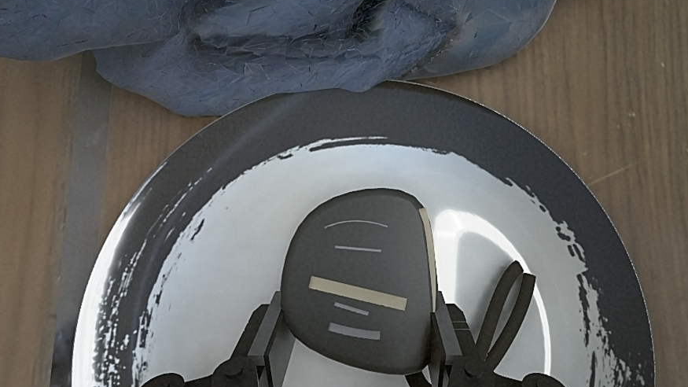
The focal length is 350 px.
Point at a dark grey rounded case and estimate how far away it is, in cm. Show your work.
Location: (377, 283)
Edges: (356, 190), (361, 369)
Size in pixels = √((361 − 356)² + (369 − 190)²) = 179 px
Actual size ≈ 6.5 cm
Distance = focal length × actual size ÷ size in pixels = 350 × 6.5 ÷ 179 = 12.7 cm
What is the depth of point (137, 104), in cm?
18.8
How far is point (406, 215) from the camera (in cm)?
13.0
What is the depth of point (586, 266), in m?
0.167
